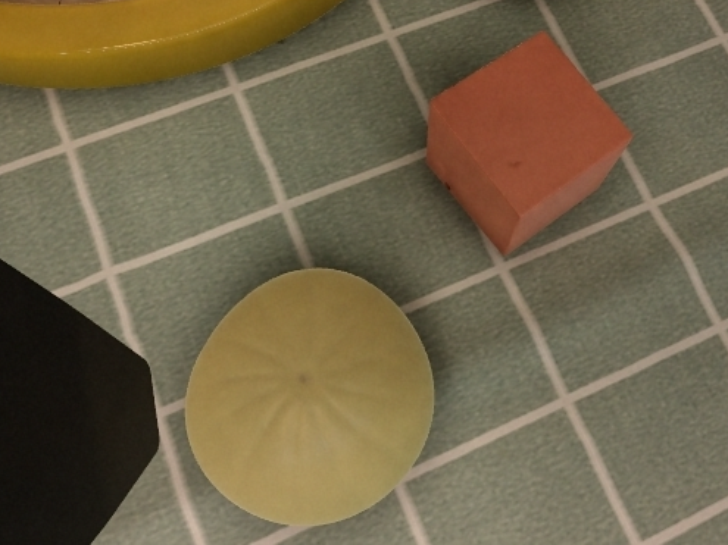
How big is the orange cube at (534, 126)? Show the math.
Physical size ≈ 4.6 cm
Edge pixels: (451, 195), (589, 82)
Apparent size = sqrt((589 - 451)^2 + (195 - 82)^2) = 178 px
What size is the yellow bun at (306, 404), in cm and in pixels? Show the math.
Physical size ≈ 5.3 cm
Edge pixels: (219, 492), (401, 310)
Apparent size = sqrt((401 - 219)^2 + (492 - 310)^2) = 257 px
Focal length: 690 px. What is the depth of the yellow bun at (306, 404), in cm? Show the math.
Distance = focal length * physical size / apparent size = 690 * 5.3 / 257 = 14.2 cm
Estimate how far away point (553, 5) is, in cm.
21.0
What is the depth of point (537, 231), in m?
0.18
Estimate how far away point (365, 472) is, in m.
0.14
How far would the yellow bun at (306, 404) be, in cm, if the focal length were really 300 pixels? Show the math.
Distance = focal length * physical size / apparent size = 300 * 5.3 / 257 = 6.2 cm
